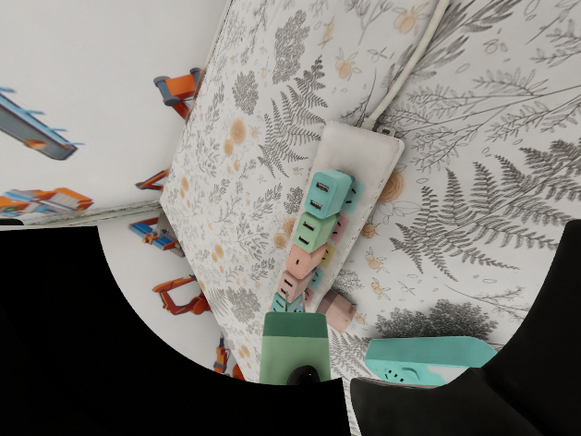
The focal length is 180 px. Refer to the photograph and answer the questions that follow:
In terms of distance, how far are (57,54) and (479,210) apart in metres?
0.534

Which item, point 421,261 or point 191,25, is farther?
point 191,25

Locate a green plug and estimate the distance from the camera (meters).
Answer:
[290,351], 0.107 meters

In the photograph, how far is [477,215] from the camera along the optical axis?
16.4 centimetres

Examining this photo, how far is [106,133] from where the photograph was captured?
1.232 ft

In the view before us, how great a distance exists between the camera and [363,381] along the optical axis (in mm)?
79

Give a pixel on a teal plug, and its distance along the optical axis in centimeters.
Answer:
(334, 195), 16.2 centimeters

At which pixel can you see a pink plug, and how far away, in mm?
(337, 308), 251 mm

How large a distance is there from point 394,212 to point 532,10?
16.2 cm

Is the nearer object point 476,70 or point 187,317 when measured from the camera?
point 476,70

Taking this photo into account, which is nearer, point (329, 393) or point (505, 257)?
point (329, 393)

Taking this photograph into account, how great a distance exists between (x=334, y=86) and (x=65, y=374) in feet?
0.856

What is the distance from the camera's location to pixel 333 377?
0.330 m

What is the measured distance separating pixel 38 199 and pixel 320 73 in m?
0.681

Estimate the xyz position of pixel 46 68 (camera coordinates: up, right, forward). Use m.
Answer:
(0.207, -0.338, 0.255)

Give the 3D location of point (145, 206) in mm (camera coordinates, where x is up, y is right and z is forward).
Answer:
(41, -518, 657)

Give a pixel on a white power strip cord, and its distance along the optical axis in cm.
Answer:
(393, 90), 17.1 cm

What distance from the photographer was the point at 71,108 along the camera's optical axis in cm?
30.9

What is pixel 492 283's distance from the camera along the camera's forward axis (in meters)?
0.169

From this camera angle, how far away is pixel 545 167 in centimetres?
13.5

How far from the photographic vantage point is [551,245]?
0.143 meters

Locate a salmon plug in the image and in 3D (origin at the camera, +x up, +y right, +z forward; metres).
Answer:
[303,266], at (-0.055, 0.015, 0.208)
